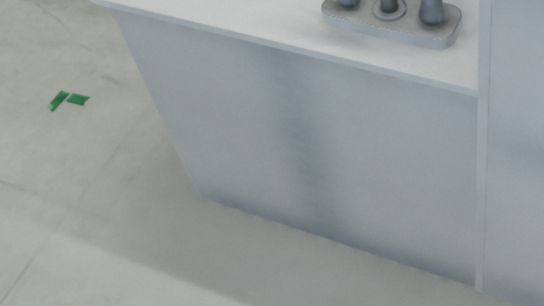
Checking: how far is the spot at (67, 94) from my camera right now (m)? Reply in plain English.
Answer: It's 1.490 m away.
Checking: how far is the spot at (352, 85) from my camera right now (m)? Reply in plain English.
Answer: It's 0.837 m away.
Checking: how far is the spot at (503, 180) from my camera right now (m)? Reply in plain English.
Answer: It's 0.833 m away.
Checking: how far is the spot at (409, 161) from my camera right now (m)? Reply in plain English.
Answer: It's 0.903 m away.
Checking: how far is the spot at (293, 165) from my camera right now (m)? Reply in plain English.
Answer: It's 1.042 m away.
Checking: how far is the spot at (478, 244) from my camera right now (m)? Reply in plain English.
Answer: It's 0.967 m away.
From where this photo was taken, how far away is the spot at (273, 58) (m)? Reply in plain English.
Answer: 0.868 m.
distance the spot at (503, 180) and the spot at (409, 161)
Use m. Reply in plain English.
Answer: That's roughly 0.120 m.
